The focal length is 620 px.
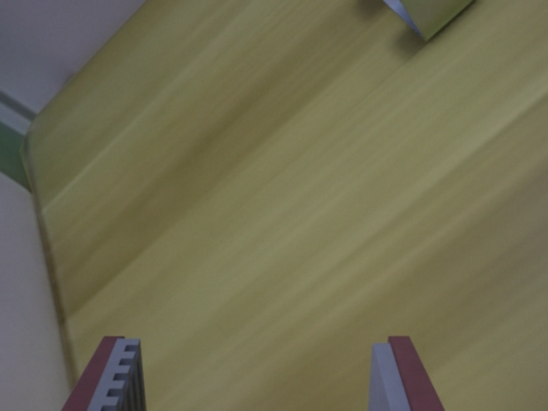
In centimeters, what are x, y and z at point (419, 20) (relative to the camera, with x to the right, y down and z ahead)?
(6.1, -7.7, 26.0)

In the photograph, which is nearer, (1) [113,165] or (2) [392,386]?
(2) [392,386]

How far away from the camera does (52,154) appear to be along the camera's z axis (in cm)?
41.2

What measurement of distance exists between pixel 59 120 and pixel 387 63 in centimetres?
24.4

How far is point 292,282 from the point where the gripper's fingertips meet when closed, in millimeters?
150

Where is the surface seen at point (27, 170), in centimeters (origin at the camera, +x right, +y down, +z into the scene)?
(-16.8, -2.4, 42.3)

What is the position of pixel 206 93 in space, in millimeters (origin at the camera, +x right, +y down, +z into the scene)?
(-37, -62, 345)

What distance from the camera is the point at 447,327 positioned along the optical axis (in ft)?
0.717

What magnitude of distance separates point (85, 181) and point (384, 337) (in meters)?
0.223

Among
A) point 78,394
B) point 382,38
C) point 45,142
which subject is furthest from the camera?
point 45,142

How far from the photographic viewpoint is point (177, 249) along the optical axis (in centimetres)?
31.1

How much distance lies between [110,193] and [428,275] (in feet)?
0.662

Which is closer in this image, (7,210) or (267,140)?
(267,140)

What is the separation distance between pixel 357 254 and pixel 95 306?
154mm

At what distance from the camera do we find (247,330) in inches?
10.54

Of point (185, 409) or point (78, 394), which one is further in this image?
point (185, 409)

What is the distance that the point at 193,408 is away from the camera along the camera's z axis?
0.879 feet

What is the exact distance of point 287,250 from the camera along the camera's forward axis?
0.271 meters

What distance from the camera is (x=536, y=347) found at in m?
0.200

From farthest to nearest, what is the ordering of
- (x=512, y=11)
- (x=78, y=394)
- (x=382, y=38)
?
1. (x=382, y=38)
2. (x=512, y=11)
3. (x=78, y=394)

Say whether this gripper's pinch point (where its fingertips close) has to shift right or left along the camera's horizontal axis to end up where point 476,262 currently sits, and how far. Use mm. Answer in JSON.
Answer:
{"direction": "right", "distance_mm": 75}

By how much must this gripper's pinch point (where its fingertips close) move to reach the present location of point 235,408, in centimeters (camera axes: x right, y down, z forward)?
(-1.3, 5.1, 14.2)

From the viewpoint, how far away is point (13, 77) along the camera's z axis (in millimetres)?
439

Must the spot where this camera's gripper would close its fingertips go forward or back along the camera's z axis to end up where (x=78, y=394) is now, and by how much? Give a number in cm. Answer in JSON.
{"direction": "back", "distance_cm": 1.8}

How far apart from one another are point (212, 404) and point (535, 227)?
147 millimetres

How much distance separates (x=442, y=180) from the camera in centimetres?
24.2

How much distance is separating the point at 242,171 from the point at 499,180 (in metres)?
0.125
